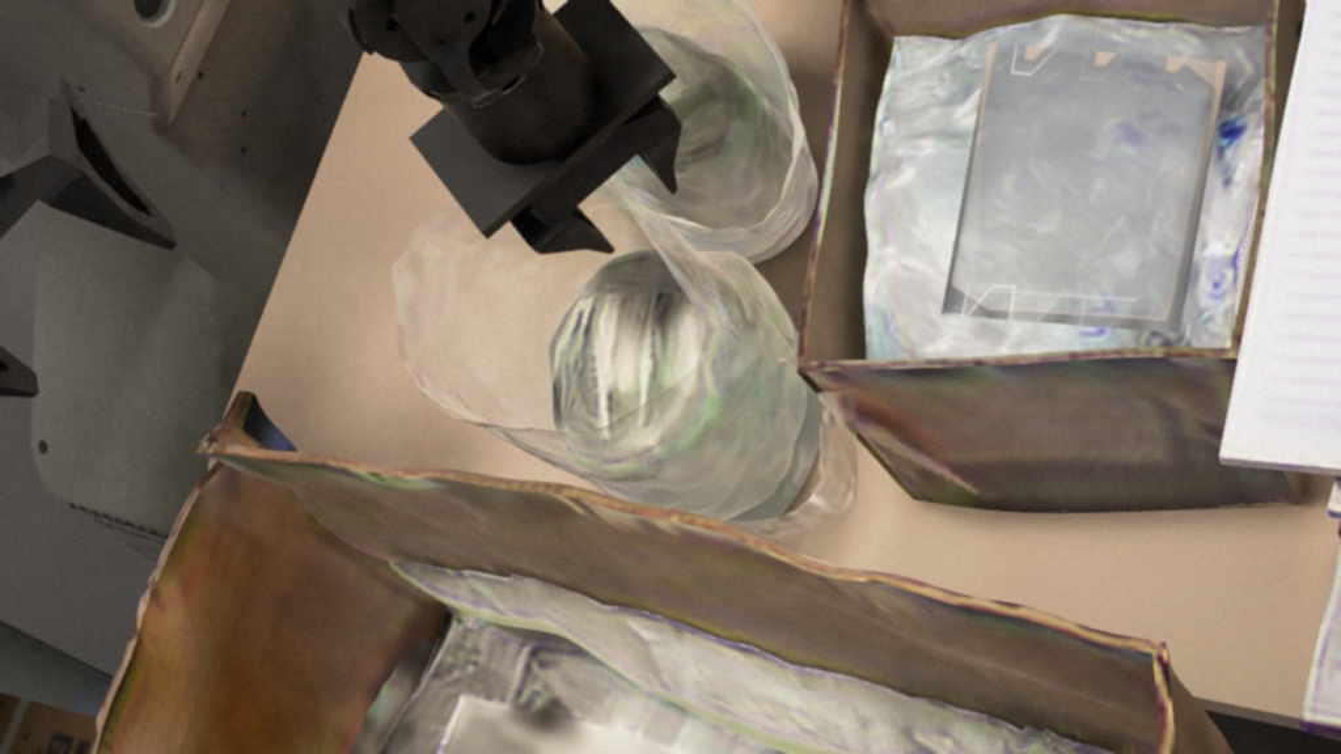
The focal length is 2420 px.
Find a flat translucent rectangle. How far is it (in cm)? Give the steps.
Location: (1045, 151)
Edges: (966, 168), (1201, 208)
Span in pixels = √((1201 − 966)² + (208 − 168)²) = 238 px
Physical span ≈ 10.0 cm
Distance = focal length × physical span ÷ span in pixels = 2420 × 10.0 ÷ 238 = 101.7 cm
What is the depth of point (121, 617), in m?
2.05
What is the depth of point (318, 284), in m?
1.34
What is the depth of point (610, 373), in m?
1.10
